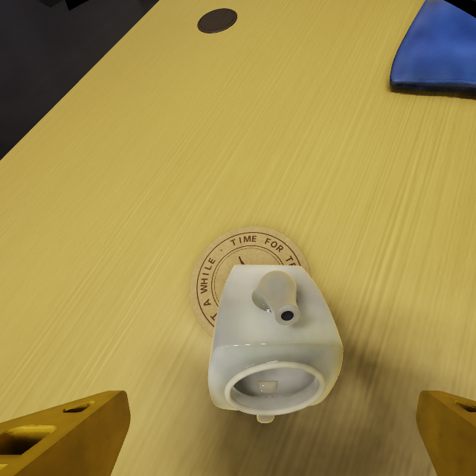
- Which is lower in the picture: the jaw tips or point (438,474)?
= Point (438,474)
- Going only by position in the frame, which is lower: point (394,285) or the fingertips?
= The fingertips
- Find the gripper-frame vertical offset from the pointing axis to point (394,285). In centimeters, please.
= down 1.0
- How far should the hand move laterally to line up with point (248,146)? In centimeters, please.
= left 2.1
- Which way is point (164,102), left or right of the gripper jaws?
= left
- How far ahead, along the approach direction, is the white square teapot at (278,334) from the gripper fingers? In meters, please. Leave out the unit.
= 0.032
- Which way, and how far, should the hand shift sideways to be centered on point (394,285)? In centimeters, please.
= right 9.0
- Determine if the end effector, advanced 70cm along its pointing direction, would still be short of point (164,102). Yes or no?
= No
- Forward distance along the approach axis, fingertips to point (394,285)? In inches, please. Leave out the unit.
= 4.4
